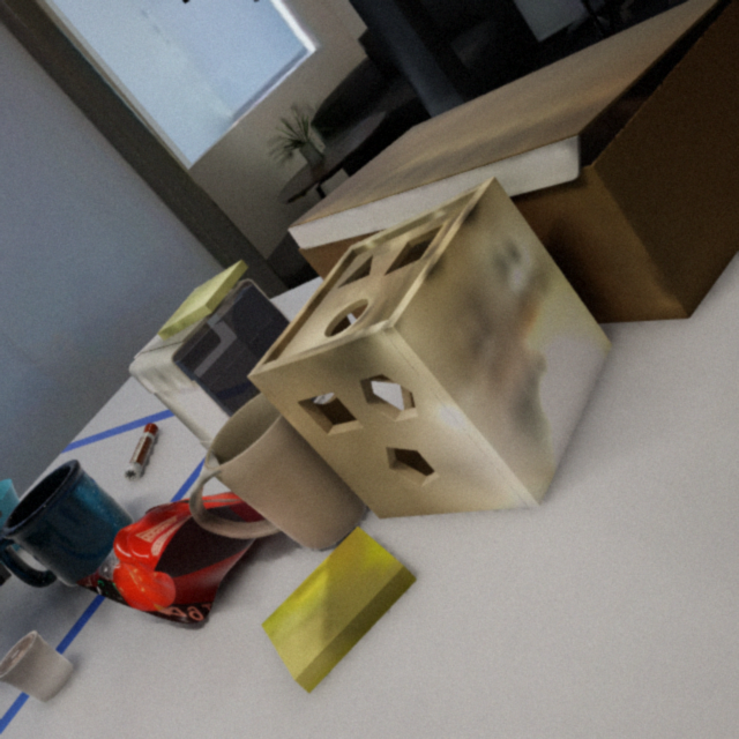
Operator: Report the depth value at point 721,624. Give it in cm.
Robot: 34.0cm
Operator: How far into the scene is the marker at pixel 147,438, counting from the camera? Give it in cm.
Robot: 107.8cm
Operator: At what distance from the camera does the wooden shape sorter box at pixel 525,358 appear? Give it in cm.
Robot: 48.9cm
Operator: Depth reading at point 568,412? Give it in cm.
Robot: 50.7cm
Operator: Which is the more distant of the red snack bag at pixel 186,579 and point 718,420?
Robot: the red snack bag at pixel 186,579
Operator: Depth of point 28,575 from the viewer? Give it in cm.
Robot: 88.9cm
